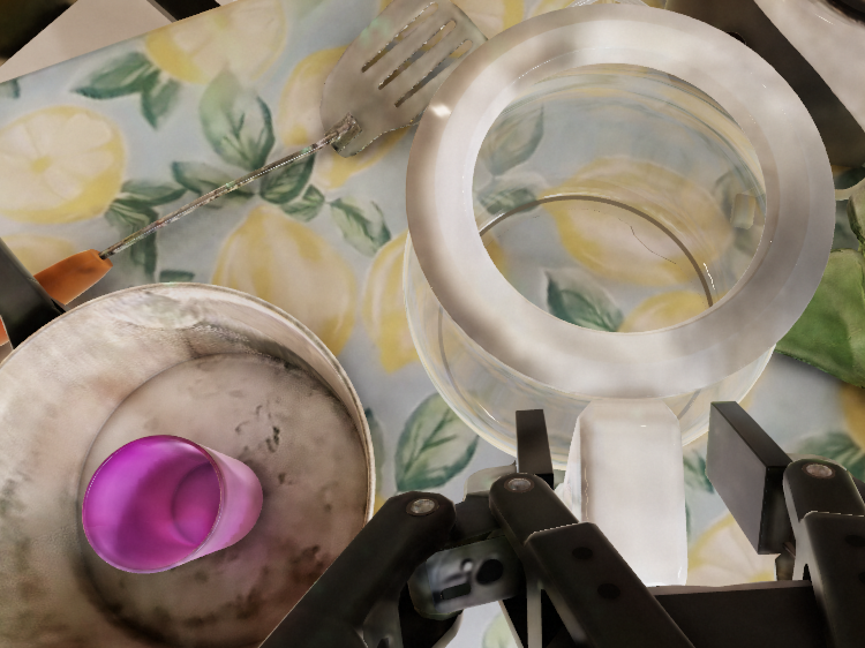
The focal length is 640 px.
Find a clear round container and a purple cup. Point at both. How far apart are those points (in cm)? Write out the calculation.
Clear round container: pixel (750, 223), depth ≈ 26.1 cm
Purple cup: pixel (134, 491), depth ≈ 26.1 cm
Difference in the image plane ≈ 27.3 cm
Depth difference = 26.1 − 26.1 = 0.0 cm
Total distance = √(difference in the image plane² + depth difference²) = √(27.3² + 0.0²) = 27.3 cm
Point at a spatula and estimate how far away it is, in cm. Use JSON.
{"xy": [345, 125], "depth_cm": 31.7}
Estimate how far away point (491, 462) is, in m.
0.293
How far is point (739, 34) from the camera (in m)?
0.297
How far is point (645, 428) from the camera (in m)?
0.156
